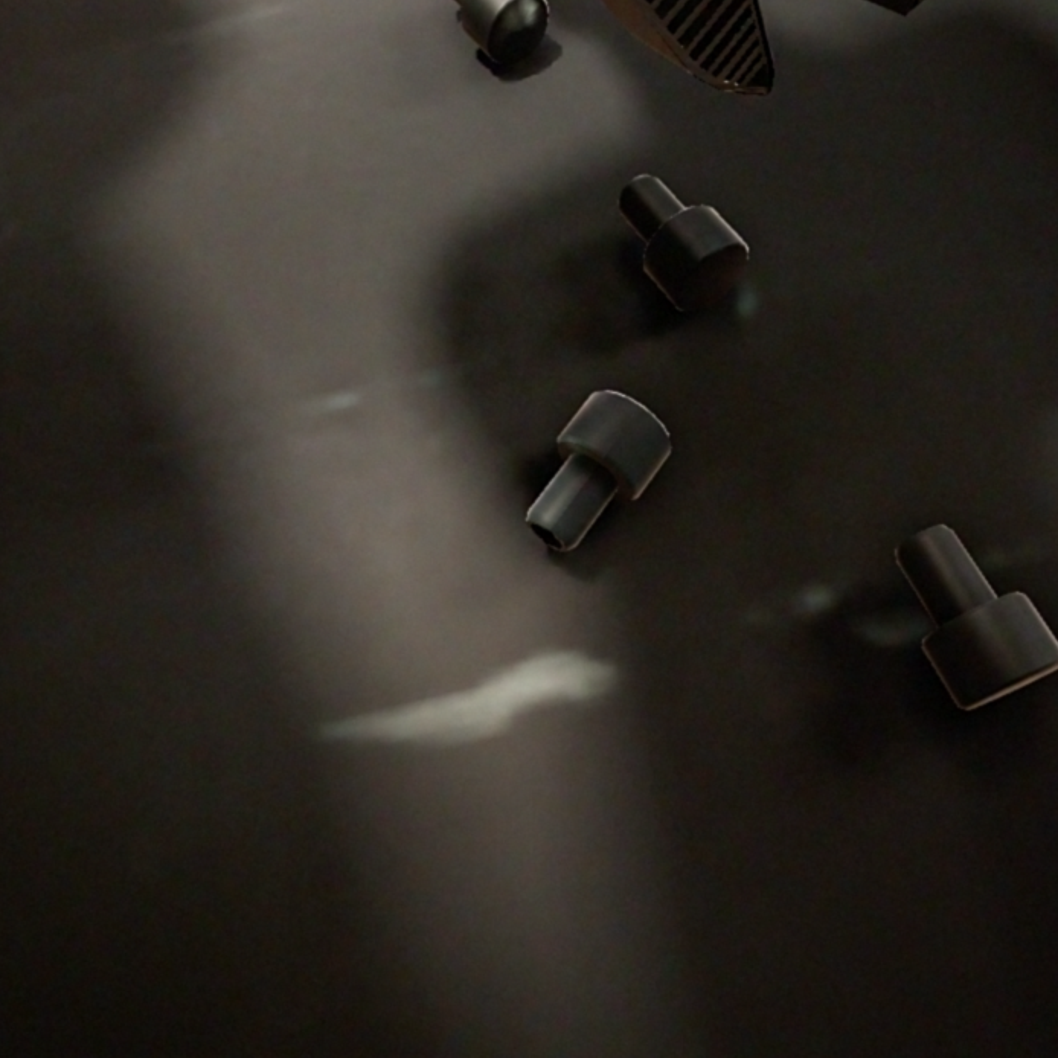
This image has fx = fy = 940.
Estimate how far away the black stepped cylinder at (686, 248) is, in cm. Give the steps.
Physical span ≈ 3.4 cm
Edge pixels: (628, 184), (726, 292)
Apparent span = √((726 − 628)² + (292 − 184)²) = 146 px
Depth = focal length × physical span ÷ apparent span = 940 × 3.4 ÷ 146 = 21.9 cm
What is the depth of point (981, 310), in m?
0.212
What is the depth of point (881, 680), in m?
0.181
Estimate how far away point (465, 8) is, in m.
0.248
